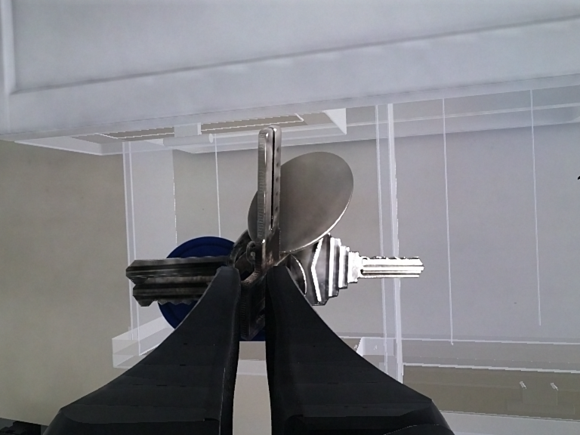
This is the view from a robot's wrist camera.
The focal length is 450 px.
Input: In this picture, how far from the camera is point (99, 87)?
Output: 20 cm
Input: Compute the depth of point (98, 402) in camera coordinates.
Output: 6 cm
Input: Depth reading at point (208, 46)?
Output: 19 cm
Input: Report the depth value at point (231, 285).
Output: 11 cm
Input: Quick one: depth of point (114, 171)?
Output: 47 cm
